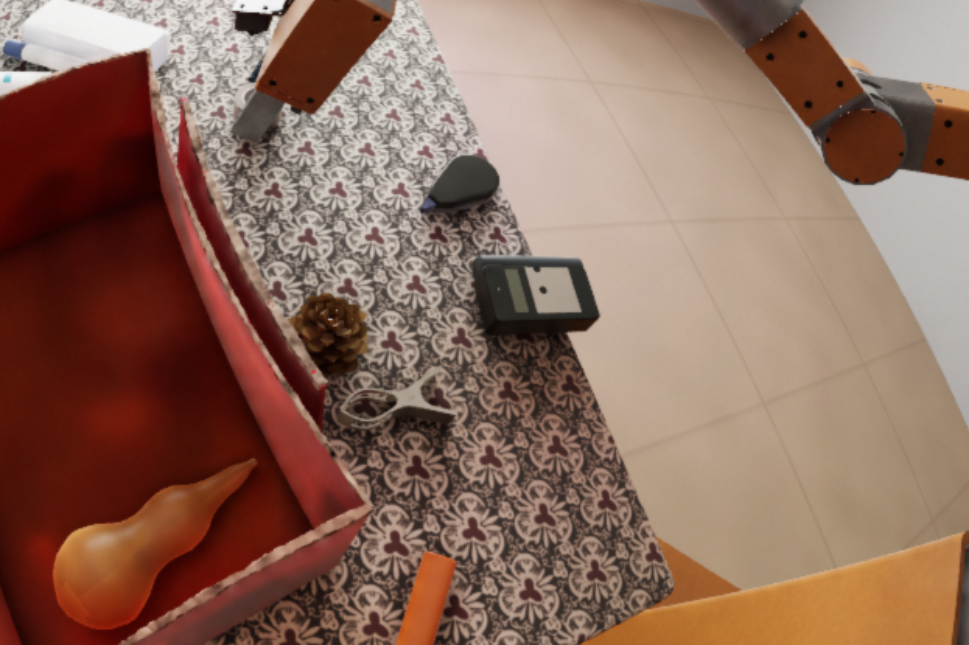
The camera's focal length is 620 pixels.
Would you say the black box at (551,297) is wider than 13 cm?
No
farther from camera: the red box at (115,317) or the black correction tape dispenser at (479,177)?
black correction tape dispenser
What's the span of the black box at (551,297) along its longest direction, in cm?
8.8
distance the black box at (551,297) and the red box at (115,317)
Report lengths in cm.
29.5
